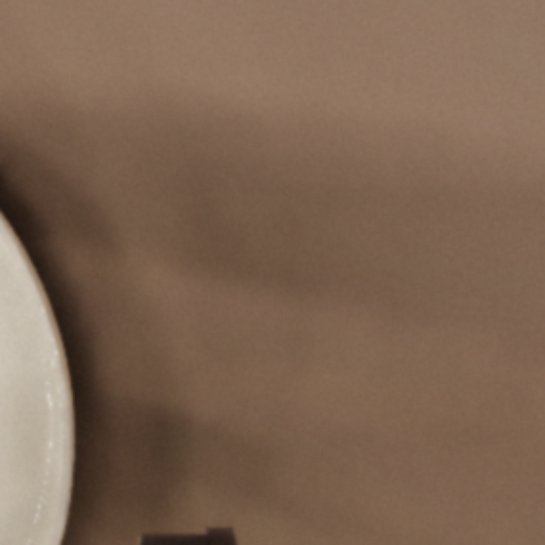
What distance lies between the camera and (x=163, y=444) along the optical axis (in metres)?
0.317

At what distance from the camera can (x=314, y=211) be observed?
292mm

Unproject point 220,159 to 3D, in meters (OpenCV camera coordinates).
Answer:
(-0.014, -0.030, 0.299)

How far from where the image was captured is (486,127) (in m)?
0.274

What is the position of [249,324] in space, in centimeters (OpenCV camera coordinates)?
(-0.6, 1.4, 30.2)

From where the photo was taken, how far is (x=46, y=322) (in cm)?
29.0

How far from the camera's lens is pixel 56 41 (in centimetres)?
31.1

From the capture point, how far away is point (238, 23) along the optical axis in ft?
0.958

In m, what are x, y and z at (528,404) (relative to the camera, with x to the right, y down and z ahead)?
(0.062, 0.032, 0.279)

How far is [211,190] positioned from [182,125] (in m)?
0.019

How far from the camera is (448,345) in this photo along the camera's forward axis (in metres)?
0.284

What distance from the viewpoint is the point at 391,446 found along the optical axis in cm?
29.3

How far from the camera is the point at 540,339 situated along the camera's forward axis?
0.905 feet
